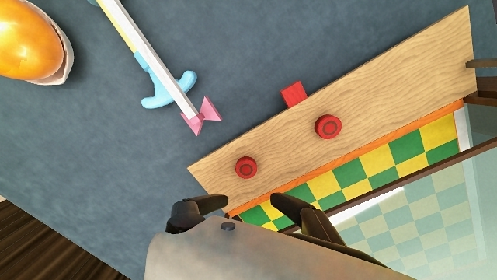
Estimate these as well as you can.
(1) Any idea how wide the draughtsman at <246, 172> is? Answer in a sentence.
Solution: In reality, the draughtsman at <246, 172> is 25 mm wide.
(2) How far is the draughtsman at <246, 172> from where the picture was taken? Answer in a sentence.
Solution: The z-distance from the camera to the draughtsman at <246, 172> is 193 mm.
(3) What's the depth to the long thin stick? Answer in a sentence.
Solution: The photo places the long thin stick at a depth of 115 mm.
